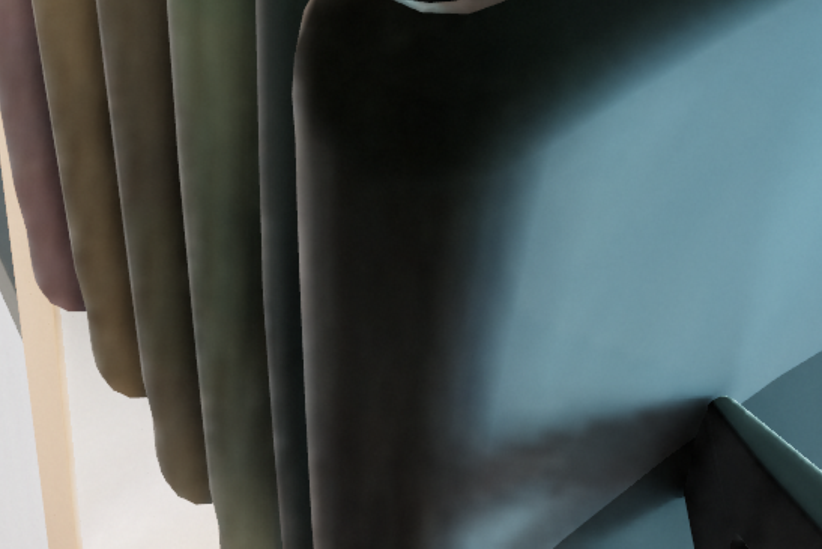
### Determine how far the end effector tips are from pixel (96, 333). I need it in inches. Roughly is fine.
It measures 2in.

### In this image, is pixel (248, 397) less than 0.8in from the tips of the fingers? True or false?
True.

